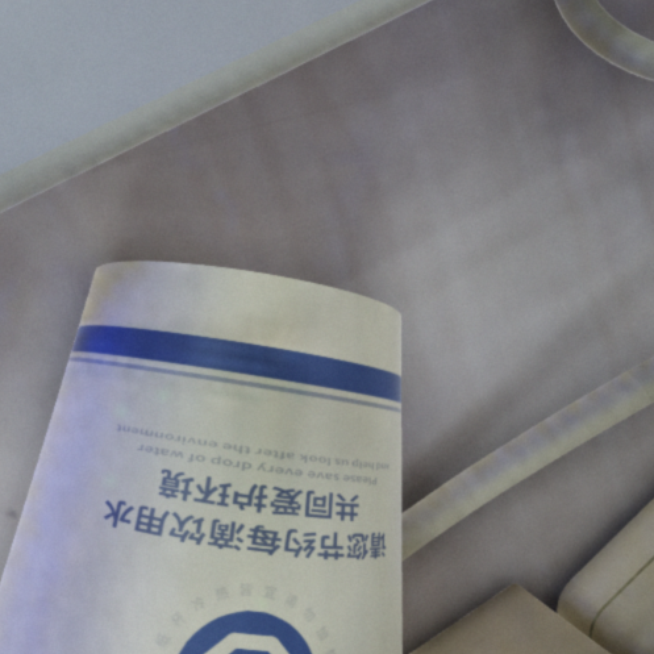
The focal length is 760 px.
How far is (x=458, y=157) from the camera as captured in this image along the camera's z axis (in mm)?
167

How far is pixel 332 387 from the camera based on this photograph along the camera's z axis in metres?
0.102

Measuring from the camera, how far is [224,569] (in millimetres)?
91

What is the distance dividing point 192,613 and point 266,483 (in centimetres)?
1.8

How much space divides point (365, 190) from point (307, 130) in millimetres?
17

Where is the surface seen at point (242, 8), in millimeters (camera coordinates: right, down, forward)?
(-10, -35, 84)

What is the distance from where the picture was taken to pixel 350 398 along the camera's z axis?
10.3 cm

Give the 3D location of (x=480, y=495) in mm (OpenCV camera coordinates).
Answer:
(30, 35, 160)

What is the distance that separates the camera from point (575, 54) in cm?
17.4

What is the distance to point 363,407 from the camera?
10.5cm

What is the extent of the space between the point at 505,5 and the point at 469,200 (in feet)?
0.128

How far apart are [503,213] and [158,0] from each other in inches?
4.31

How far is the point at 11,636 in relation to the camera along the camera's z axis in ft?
0.312

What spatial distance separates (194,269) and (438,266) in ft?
0.265

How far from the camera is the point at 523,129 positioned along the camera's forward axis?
172 millimetres

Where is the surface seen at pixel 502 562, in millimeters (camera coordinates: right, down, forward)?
(42, 58, 193)

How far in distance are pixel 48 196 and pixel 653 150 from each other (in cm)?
13.6

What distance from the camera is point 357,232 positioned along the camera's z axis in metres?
0.160
